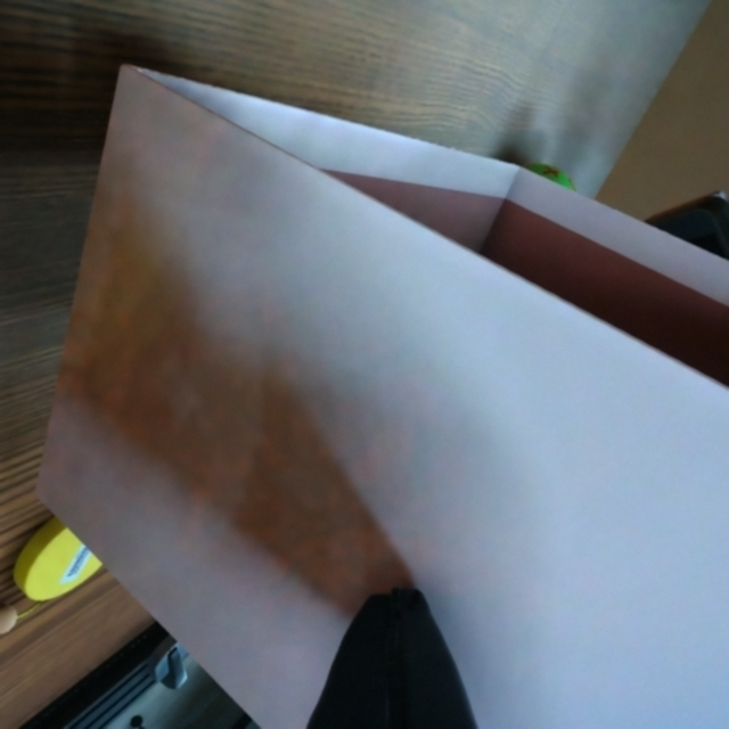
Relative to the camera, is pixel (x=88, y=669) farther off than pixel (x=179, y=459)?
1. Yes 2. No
1. Yes
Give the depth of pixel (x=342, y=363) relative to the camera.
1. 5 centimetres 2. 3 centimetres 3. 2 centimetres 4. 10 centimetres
4. 10 centimetres
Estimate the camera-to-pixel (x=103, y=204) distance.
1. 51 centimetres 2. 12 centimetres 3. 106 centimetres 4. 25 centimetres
2. 12 centimetres
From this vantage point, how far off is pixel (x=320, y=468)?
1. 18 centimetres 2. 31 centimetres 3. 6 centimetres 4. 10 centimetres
4. 10 centimetres
